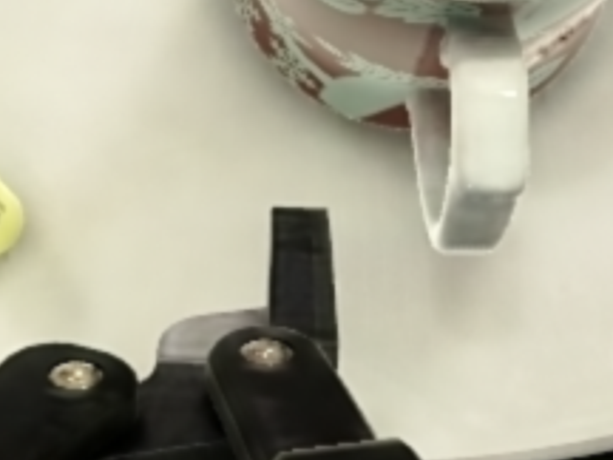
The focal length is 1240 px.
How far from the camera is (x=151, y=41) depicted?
0.973 feet

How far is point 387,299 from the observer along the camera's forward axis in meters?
0.29

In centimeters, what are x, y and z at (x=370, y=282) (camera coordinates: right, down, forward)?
(1.4, 1.2, 28.9)

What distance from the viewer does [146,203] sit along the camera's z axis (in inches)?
11.40

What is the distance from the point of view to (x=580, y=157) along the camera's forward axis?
0.973ft

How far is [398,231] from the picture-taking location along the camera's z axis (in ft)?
0.96

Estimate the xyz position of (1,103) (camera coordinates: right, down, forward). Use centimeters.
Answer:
(-7.4, -3.0, 29.2)

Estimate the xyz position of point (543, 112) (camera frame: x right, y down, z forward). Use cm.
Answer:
(5.6, -2.8, 29.8)

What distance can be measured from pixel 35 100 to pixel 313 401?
19.5 cm

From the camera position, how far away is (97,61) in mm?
295

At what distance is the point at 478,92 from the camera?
208 mm

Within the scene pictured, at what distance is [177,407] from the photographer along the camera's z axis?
0.12 m

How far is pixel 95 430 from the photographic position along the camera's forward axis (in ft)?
0.37
